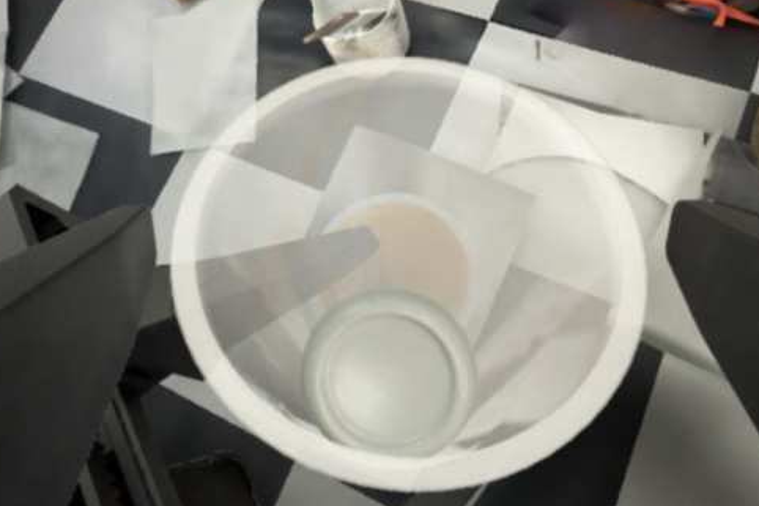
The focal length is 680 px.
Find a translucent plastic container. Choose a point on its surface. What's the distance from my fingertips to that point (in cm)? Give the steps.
Where the fingertips would meet: at (411, 233), depth: about 11.2 cm
Translucent plastic container: at (425, 260), depth: about 17.4 cm
Forward = object depth - fingertip depth = 17.4 - 11.2 = 6.2 cm
Right of the fingertips: about 0.9 cm
Down from the fingertips: about 1.4 cm
Straight-line distance = sqrt(forward^2 + right^2 + down^2) = sqrt(6.2^2 + 0.9^2 + 1.4^2) = 6.4 cm
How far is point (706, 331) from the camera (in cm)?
10.0
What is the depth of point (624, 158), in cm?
34.7
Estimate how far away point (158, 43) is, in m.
0.440
